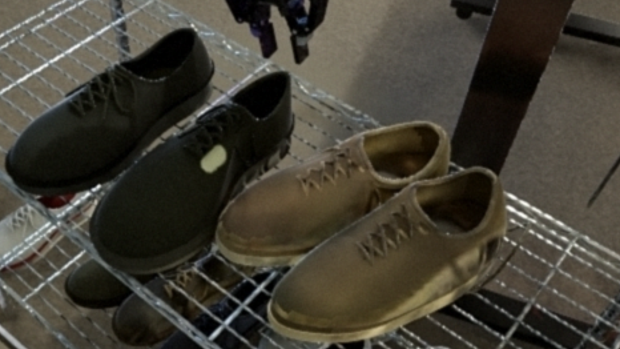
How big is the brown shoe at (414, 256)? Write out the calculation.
True size ~ 26.4 cm
Edges: (295, 338), (504, 195)
Size in the image = sqrt((504 - 295)**2 + (338 - 195)**2) = 253 px
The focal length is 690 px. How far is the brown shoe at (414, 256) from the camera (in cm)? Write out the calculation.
Distance = focal length * true size / size in the image = 690 * 26.4 / 253 = 72.0 cm
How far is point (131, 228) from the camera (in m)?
0.740
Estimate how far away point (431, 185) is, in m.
0.756
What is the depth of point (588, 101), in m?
1.828
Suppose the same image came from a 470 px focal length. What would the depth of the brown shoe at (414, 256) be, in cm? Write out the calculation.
Distance = focal length * true size / size in the image = 470 * 26.4 / 253 = 49.0 cm
